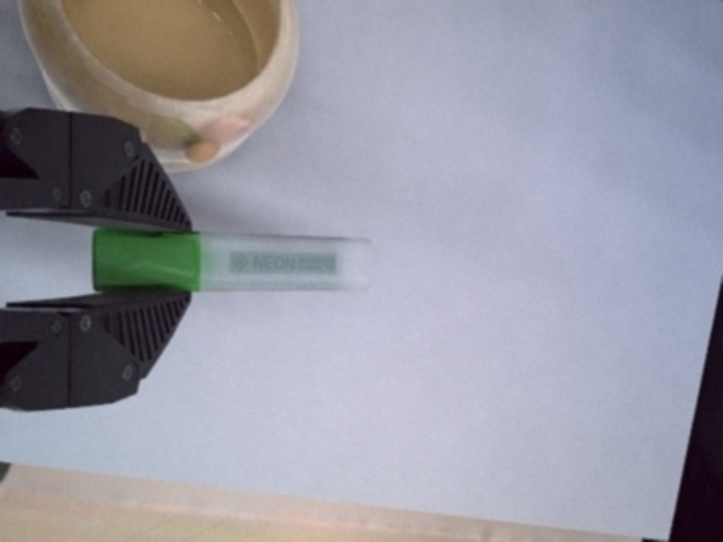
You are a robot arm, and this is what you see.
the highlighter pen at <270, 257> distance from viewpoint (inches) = 8
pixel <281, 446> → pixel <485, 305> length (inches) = 7
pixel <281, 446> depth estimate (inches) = 12
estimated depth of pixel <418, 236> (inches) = 14
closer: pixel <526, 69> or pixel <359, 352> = pixel <359, 352>
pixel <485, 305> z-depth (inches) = 15
